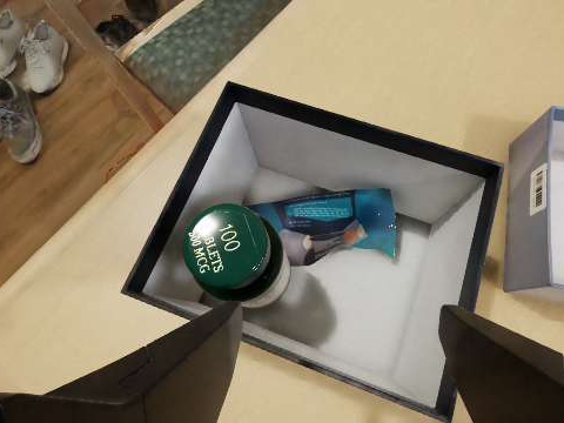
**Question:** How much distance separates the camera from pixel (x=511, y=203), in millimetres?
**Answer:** 262 mm

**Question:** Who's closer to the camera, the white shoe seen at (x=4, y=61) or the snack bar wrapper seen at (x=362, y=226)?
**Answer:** the snack bar wrapper

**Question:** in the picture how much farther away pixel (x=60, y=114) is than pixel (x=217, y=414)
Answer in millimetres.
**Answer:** 1171 mm

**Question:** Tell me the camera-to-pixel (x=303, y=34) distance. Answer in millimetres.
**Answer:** 335 mm

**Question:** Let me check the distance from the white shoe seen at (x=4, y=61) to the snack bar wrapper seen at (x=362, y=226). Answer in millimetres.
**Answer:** 1544 mm

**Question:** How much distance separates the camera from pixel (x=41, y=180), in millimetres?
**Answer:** 1189 mm

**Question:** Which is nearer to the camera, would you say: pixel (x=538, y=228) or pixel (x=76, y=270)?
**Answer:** pixel (x=538, y=228)

